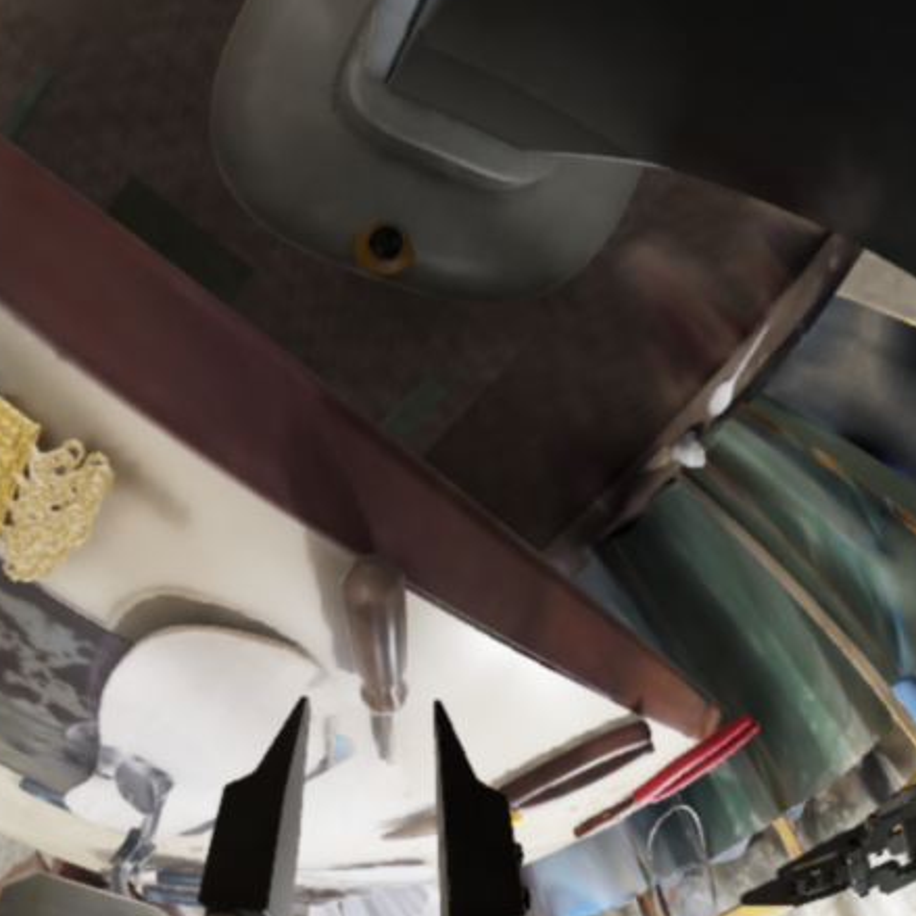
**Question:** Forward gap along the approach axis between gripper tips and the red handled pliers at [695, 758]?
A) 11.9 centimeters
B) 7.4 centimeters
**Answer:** B) 7.4 centimeters

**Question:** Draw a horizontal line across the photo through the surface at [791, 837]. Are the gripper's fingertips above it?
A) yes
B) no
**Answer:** A) yes

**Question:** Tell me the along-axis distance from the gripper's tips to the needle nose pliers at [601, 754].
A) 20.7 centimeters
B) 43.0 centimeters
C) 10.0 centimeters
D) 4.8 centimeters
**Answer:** D) 4.8 centimeters

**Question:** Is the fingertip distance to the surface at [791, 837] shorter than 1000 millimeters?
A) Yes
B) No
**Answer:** A) Yes

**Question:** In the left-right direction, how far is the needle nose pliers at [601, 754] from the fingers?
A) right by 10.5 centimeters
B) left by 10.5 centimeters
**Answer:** A) right by 10.5 centimeters

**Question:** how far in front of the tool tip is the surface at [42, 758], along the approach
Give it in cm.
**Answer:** 1.7 centimeters.

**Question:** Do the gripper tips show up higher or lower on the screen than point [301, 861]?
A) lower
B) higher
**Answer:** B) higher

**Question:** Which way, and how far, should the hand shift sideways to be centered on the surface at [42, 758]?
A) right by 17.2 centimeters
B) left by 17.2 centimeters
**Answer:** B) left by 17.2 centimeters

